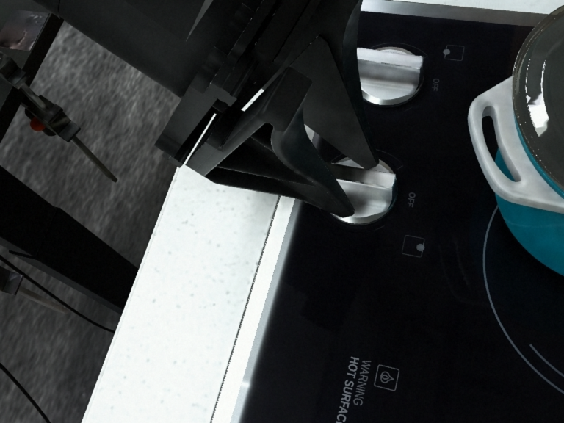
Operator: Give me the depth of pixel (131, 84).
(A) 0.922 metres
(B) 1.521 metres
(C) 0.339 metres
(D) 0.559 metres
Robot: B
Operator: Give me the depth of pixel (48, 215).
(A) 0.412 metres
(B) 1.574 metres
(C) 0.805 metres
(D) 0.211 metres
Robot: C
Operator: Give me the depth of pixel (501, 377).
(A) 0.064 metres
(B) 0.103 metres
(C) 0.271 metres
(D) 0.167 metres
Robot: C
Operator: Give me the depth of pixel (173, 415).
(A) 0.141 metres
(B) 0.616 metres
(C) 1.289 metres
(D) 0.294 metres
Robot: D
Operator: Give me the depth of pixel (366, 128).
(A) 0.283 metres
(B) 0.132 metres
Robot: A
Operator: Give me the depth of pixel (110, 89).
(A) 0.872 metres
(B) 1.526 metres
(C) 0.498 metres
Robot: B
